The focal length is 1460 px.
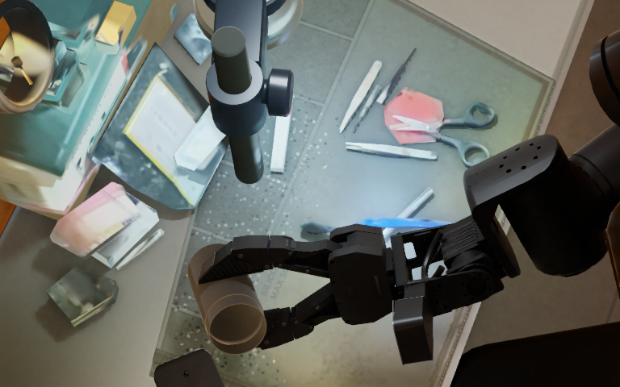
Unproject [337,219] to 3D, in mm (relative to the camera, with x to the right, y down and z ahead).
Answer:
(30, 28, 1560)

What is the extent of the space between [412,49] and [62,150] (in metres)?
0.42

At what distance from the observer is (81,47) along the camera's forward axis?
58.19 inches

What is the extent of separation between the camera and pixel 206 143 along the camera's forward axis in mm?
1578

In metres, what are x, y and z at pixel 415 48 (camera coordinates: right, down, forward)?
(0.118, -0.163, 1.634)

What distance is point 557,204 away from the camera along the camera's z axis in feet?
4.40

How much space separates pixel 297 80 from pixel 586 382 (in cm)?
60.2

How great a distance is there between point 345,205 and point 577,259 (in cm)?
29.6

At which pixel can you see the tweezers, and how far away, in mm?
(349, 113), 1600 mm

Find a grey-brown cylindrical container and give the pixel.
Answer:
(245, 330)

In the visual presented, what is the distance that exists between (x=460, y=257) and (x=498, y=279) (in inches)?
1.62

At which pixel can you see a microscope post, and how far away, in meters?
(228, 63), 1.326 meters

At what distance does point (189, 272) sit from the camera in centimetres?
146.7

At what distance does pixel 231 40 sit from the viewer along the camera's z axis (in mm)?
1319

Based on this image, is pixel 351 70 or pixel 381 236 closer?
pixel 381 236

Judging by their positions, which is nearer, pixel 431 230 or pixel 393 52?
pixel 431 230

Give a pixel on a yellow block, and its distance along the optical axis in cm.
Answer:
(119,32), 148.8 cm

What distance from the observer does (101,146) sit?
1.55 m

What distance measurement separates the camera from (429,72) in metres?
1.63

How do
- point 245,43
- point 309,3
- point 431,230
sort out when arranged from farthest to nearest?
point 309,3, point 431,230, point 245,43

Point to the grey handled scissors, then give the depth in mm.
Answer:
(412,129), 1592 mm

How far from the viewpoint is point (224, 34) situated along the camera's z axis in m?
1.32
